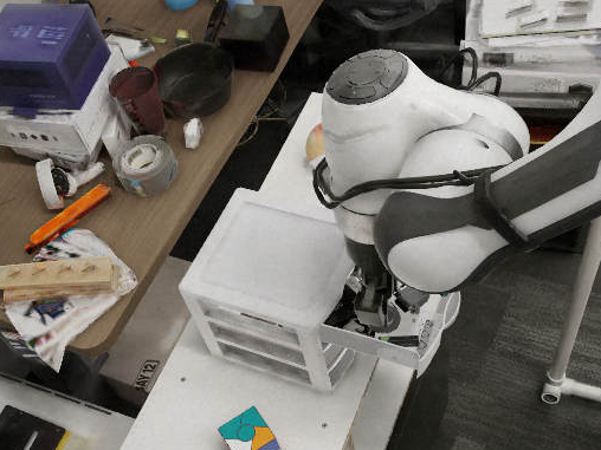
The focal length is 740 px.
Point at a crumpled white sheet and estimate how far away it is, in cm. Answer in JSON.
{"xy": [55, 330], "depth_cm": 125.7}
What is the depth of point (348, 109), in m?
0.599
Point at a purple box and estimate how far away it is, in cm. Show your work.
Location: (34, 38)
Edges: (40, 3), (40, 108)
Apparent span = 108 − 3 = 105 px
Actual span ≈ 18.6 cm
Depth = focal length × actual span ÷ apparent span = 740 × 18.6 ÷ 105 = 131.1 cm
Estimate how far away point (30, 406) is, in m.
1.618
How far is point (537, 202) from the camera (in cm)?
50.2
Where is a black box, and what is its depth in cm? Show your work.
Location: (256, 28)
Edges: (218, 35), (288, 40)
Apparent span = √((288 − 218)² + (40 − 35)²) = 70 px
Actual span ≈ 15.1 cm
Depth = focal length × actual span ÷ apparent span = 740 × 15.1 ÷ 70 = 159.6 cm
